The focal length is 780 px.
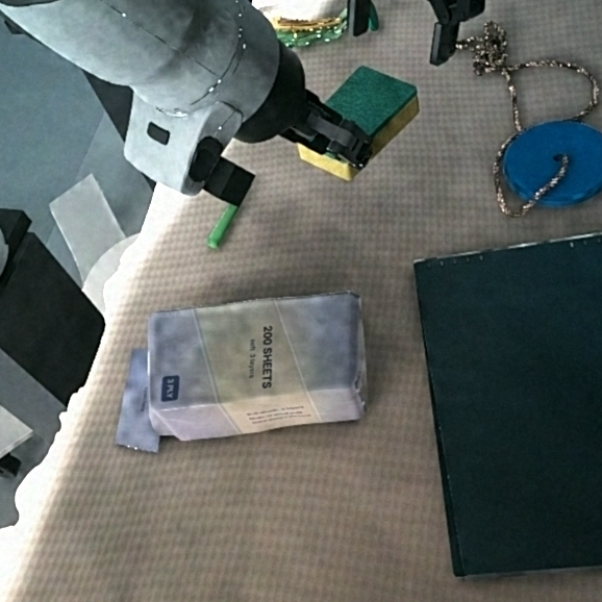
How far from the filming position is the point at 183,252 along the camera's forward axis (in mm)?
854

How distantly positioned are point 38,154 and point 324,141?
1.612 meters

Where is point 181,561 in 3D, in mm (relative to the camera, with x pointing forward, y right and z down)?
(667, -104, 226)

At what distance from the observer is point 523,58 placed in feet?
2.934

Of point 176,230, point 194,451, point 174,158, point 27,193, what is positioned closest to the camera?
point 174,158

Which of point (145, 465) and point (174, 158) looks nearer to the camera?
point (174, 158)

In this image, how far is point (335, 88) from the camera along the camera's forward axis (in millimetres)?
938

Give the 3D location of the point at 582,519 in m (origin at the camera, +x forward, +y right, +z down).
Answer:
(0.602, 0.216, 0.167)

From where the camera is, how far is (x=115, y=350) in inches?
31.66

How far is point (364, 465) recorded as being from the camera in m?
0.679

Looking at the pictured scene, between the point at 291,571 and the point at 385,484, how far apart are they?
4.24 inches

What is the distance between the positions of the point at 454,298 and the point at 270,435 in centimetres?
21.3

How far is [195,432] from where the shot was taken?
713 mm

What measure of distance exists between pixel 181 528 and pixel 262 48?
1.362 ft

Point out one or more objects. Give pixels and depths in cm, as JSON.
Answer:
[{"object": "blue disc", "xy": [521, 156], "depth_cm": 80.3}, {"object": "dark teal rectangular slab", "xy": [567, 326], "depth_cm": 69.1}, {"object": "knotted rope", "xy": [496, 44], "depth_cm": 89.6}]

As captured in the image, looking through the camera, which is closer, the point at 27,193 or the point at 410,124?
the point at 410,124

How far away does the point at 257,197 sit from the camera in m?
0.873

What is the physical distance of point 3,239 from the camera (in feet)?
2.949
